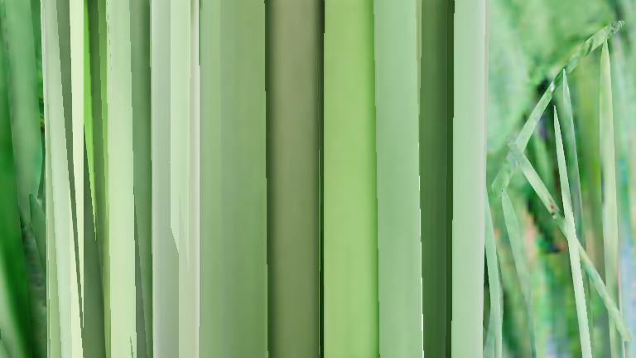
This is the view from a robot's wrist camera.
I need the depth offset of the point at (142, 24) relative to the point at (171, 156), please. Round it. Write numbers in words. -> Eight centimetres
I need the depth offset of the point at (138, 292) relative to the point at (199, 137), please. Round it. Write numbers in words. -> Eight centimetres
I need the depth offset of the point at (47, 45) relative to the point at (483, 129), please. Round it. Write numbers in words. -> Eight centimetres
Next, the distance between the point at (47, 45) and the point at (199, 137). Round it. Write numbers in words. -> Ten centimetres
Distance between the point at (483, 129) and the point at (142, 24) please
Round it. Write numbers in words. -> Eleven centimetres
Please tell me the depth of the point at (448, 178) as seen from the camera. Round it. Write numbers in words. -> Six centimetres
